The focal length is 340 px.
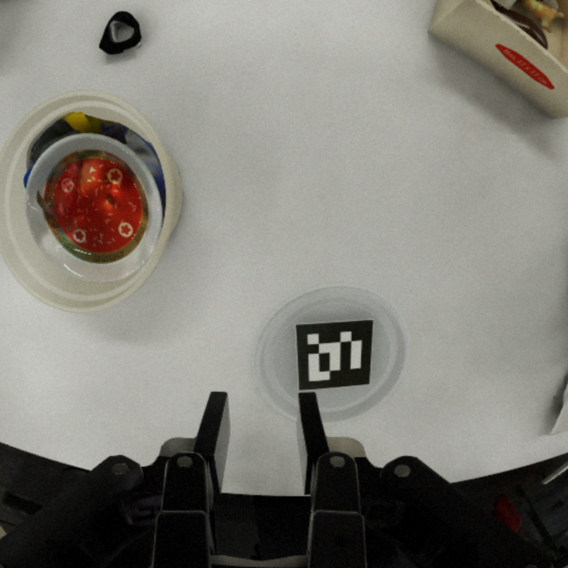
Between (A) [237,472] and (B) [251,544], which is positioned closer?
(A) [237,472]

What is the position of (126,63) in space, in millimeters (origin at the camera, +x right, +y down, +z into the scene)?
(-108, -154, 180)

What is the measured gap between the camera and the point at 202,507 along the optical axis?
0.068 m

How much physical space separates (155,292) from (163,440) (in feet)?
0.462

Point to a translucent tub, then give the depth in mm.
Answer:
(52, 290), 158 mm

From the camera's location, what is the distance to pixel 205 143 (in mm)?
200

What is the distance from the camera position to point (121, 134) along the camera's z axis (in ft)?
0.515

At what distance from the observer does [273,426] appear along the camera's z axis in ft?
0.862

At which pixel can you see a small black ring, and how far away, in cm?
(109, 40), 16.2 cm

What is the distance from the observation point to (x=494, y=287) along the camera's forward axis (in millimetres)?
238

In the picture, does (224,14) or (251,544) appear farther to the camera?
(251,544)

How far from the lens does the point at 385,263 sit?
229 millimetres

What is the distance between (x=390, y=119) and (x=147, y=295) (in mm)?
209

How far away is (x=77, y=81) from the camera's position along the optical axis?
179mm

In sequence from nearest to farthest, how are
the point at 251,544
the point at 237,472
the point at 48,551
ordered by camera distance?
1. the point at 48,551
2. the point at 237,472
3. the point at 251,544

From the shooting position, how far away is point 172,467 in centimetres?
8.1

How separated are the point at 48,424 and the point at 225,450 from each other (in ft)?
0.891

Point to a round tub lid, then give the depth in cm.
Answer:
(343, 370), 24.4 cm

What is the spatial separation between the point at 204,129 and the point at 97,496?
205 mm

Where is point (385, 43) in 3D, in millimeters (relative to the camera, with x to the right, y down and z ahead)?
(73, -167, 185)
